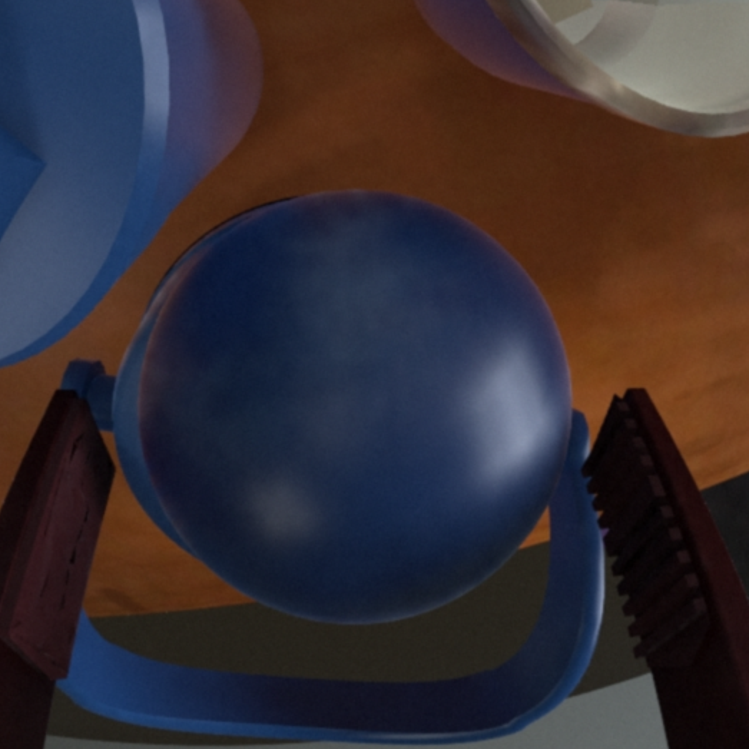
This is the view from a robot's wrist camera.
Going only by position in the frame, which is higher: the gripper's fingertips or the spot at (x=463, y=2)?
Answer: the spot at (x=463, y=2)
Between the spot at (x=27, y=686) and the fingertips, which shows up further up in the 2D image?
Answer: the fingertips
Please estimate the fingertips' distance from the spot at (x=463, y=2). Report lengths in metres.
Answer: 0.075
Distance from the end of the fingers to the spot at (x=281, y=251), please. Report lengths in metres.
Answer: 0.036
